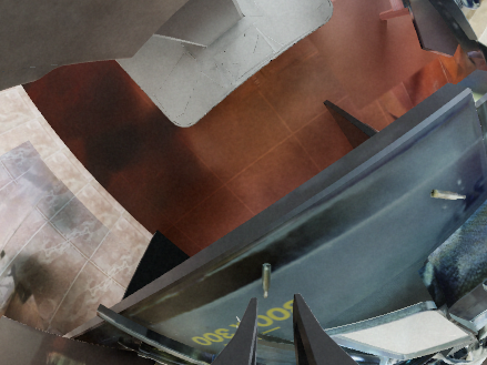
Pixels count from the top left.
Question: does the gripper need to shift right to line up with the spot at 170,342
Answer: no

Question: What's the lateral misalignment of the spot at 74,17 relative to the jaws (centimeters)?
Answer: 11.4 left

Question: From the wrist cam's point of view, where is the spot at 63,338 relative to the gripper's aim, horizontally and vertically (centimeters)?
Answer: 28.5 left, 17.1 down

Question: In the image seen by the wrist camera, must the arm shift upward or downward to aim at the spot at 170,342?
Answer: down

Question: on the wrist cam picture how far up or down is the spot at 74,17 from where the fingers aim
Use centimeters.
Answer: 16.0 up

